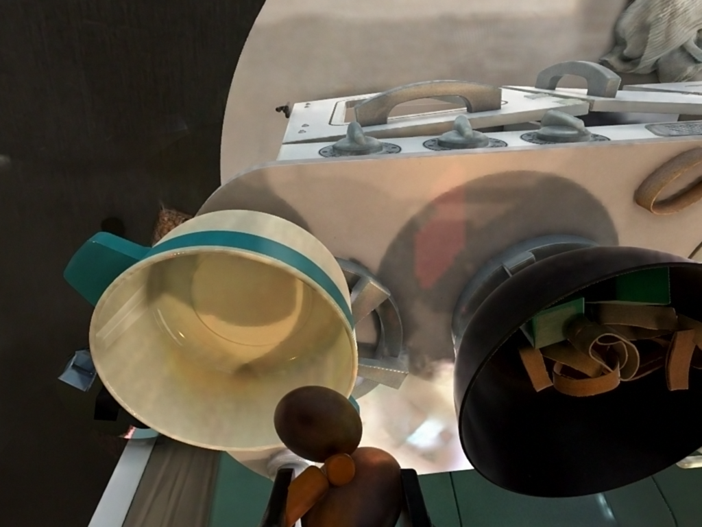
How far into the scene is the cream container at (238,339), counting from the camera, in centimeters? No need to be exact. 25 cm.
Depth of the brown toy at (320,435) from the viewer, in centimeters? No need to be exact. 14 cm.
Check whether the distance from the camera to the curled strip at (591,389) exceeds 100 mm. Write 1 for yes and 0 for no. 1
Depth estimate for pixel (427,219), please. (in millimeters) 258 mm.
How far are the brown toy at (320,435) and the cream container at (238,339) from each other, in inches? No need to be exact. 5 in.
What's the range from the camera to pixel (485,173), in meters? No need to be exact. 0.25 m.
